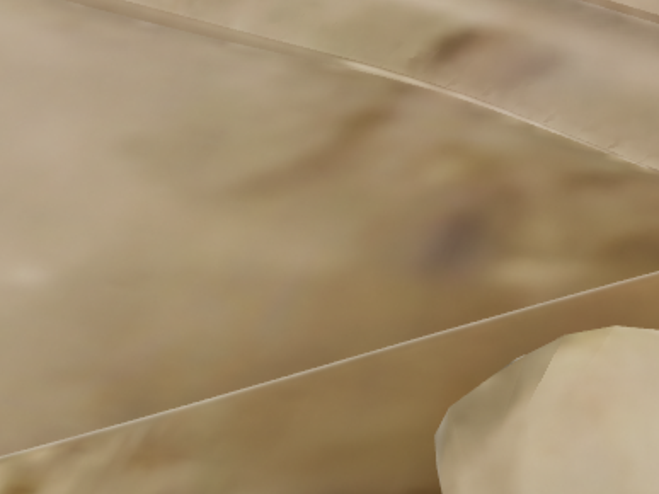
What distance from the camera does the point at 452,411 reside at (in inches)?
9.03

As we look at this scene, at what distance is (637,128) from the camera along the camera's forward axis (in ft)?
1.15

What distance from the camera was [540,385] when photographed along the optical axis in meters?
0.22

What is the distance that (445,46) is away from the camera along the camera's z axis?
1.207ft

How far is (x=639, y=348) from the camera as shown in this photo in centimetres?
21.9

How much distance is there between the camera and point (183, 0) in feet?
1.27

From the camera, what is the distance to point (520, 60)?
14.26 inches

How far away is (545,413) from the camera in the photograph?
0.22 metres
